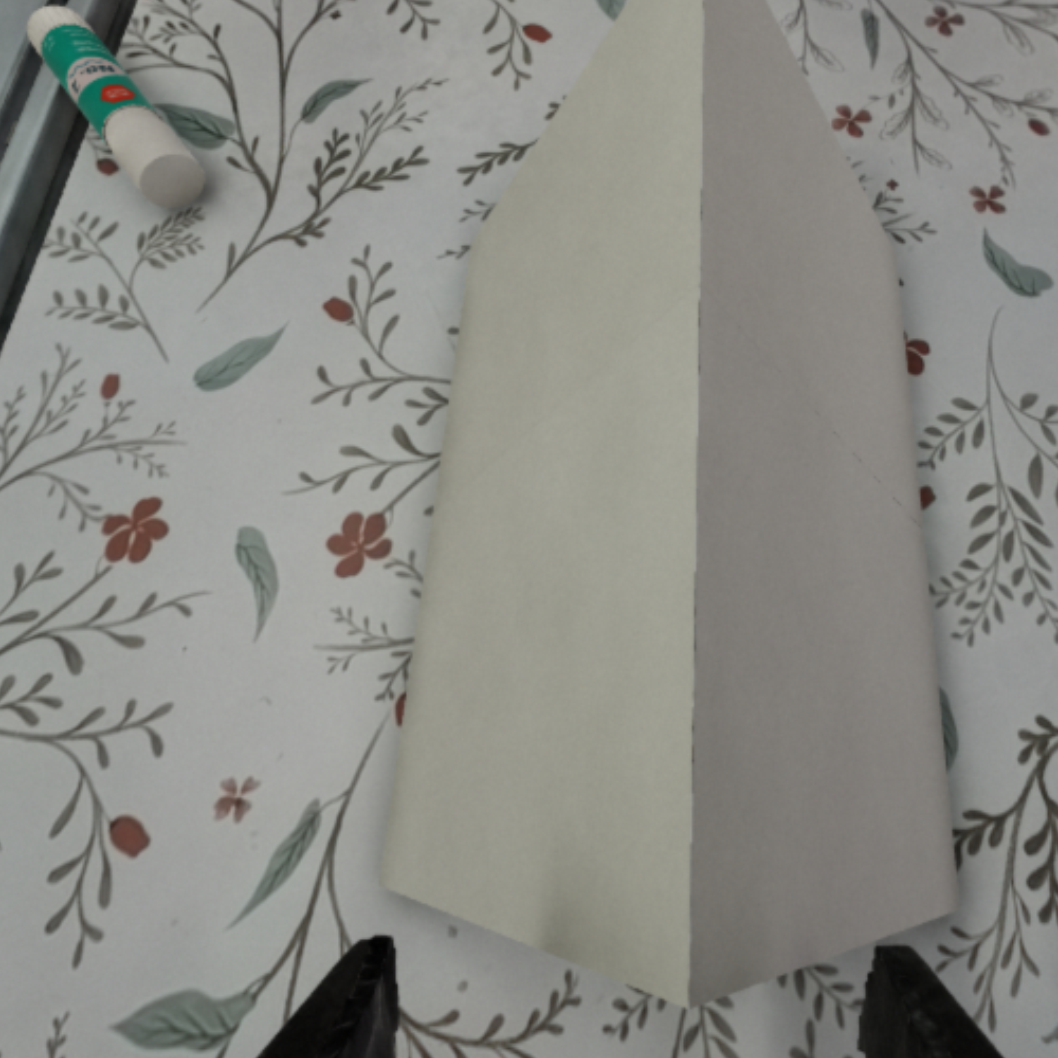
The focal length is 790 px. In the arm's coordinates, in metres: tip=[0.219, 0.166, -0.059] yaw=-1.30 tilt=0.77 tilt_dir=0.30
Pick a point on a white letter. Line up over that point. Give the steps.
White letter: pixel (788, 872)
Going straight down, the gripper lands at: (634, 977)
Offset right in the image ~ 0.021 m
Offset up in the image ~ 0.011 m
Image right, in the arm's axes = (cos(yaw), sin(yaw)) = (cos(-1.30), sin(-1.30)) = (0.267, -0.964)
Image up, in the arm's axes = (-sin(yaw), cos(yaw)) = (0.964, 0.267)
Move = offset right * image right + offset up * image up = 0.021 * (0.267, -0.964) + 0.011 * (0.964, 0.267) = (0.016, -0.017) m
New position = tip + move = (0.219, 0.166) + (0.016, -0.017) = (0.235, 0.149) m
Distance to move = sqrt(0.016**2 + (-0.017)**2) = 0.023 m
Lined up before moving (within 0.02 m)? 0.023 >= 0.02, so no
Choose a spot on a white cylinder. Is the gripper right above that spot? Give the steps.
White cylinder: pixel (159, 168)
Going straight down, the gripper lands at: (634, 977)
Offset right in the image ~ -0.156 m
Offset up in the image ~ 0.201 m
Image right, in the arm's axes = (cos(yaw), sin(yaw)) = (cos(-1.30), sin(-1.30)) = (0.267, -0.964)
Image up, in the arm's axes = (-sin(yaw), cos(yaw)) = (0.964, 0.267)
Move = offset right * image right + offset up * image up = -0.156 * (0.267, -0.964) + 0.201 * (0.964, 0.267) = (0.152, 0.204) m
New position = tip + move = (0.219, 0.166) + (0.152, 0.204) = (0.371, 0.370) m
Distance to move = sqrt(0.152**2 + 0.204**2) = 0.254 m
Lined up (within 0.02 m)? 0.254 >= 0.02, so no
